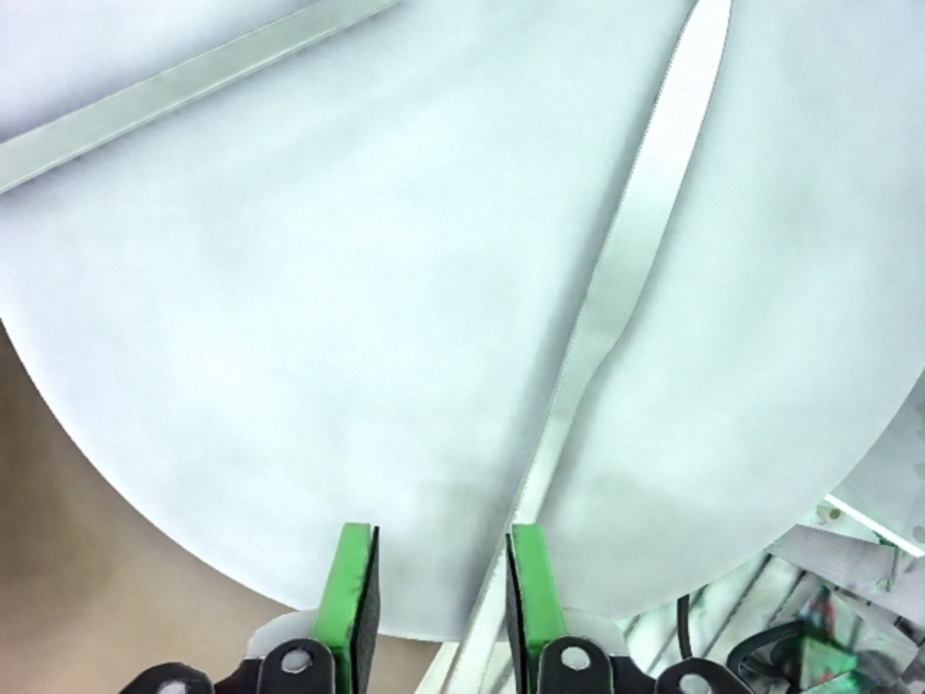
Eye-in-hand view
Query: If the hand keeps moving straight where it points, how far until the fingertips are level with point (664, 29)?
a) 3 in
b) 2 in
Result: b
Query: How much must you move, and which ways, to put your fingers on point (812, 45)?
a) 4 in to the right, 5 in down, 2 in forward
b) 4 in to the right, 5 in up, 2 in forward
c) 4 in to the left, 5 in up, 2 in forward
d) 4 in to the left, 5 in down, 2 in forward
Result: b
Query: Should the arm shift up or down, in the image from its camera, to be aimed at point (90, 168)?
a) up
b) down
Result: a
Query: Based on the wrist camera, what up or down move of the end effector aligns it with point (664, 29)?
a) 5 in down
b) 5 in up
Result: b
Query: how much do we shift the wrist sideways to center the fingers on point (664, 29)
a) 2 in to the left
b) 2 in to the right
Result: b
Query: how much further forward from the jaw tips to point (90, 168)
A rough figure will do.
Result: 1 in
